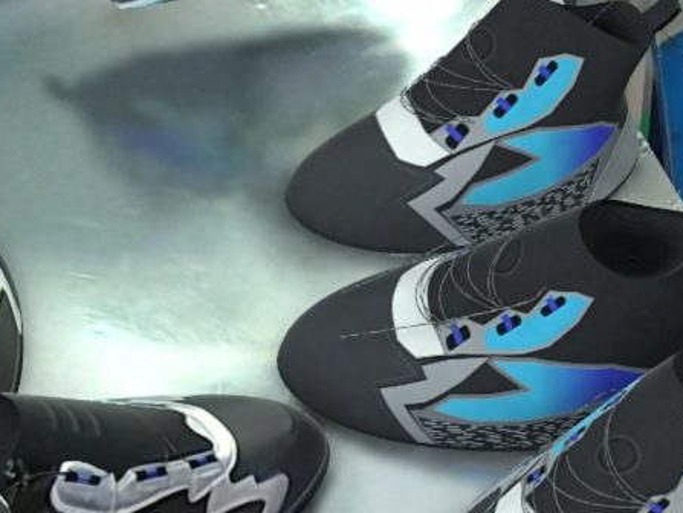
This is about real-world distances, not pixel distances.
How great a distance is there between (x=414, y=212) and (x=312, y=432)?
0.601ft

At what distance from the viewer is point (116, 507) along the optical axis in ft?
4.254

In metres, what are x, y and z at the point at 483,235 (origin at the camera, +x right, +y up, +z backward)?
(0.090, 0.013, -1.524)

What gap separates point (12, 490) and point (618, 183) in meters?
0.486

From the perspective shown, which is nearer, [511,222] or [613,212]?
[613,212]

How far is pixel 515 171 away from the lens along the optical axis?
1.512 meters

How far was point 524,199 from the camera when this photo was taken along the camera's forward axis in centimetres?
151.9

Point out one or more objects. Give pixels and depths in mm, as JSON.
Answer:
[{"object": "black shoe", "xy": [185, 461], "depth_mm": 1333}]

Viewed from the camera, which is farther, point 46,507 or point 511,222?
point 511,222

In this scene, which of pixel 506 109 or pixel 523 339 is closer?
pixel 523 339

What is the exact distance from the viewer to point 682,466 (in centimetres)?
129.5

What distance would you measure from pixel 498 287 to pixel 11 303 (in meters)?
0.310

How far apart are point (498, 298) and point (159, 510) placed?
232 millimetres

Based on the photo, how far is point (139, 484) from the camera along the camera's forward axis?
1.306 metres

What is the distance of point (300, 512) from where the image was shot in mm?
1377

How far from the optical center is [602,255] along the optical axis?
1.385 meters

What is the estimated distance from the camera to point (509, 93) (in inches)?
59.28

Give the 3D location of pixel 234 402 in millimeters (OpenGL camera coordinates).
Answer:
(-62, -84, -1399)
